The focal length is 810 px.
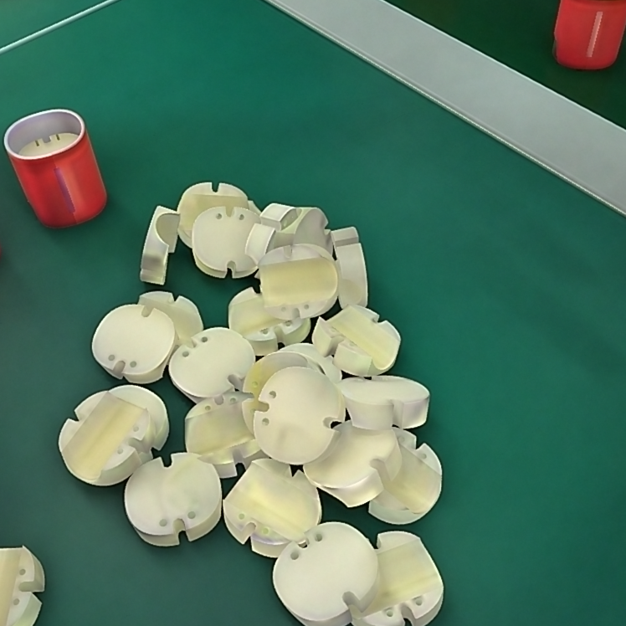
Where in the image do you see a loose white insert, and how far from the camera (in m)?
[119,351], 0.266 m

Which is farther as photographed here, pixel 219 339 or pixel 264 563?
pixel 219 339

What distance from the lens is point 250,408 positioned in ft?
0.794

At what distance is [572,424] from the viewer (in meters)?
0.253

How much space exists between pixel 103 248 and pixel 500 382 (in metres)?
0.156

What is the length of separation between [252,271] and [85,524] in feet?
0.349

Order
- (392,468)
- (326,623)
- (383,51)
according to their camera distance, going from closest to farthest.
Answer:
1. (326,623)
2. (392,468)
3. (383,51)

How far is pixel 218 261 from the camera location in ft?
0.944

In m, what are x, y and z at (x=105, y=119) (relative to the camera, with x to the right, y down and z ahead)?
(-0.094, -0.087, 0.361)

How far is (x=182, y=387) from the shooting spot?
257 mm

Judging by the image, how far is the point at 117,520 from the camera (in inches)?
9.37

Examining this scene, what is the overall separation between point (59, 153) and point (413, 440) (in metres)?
0.164

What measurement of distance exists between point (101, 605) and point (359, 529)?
0.075 m

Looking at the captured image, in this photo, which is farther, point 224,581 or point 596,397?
point 596,397

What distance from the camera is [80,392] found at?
0.878 ft

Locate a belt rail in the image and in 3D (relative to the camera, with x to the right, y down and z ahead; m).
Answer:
[608, 152], at (0.119, -0.065, 0.329)

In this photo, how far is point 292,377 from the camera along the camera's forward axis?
0.237 meters

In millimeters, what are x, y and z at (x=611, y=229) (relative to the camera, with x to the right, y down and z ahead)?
(111, -31, 305)

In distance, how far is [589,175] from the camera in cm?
32.1
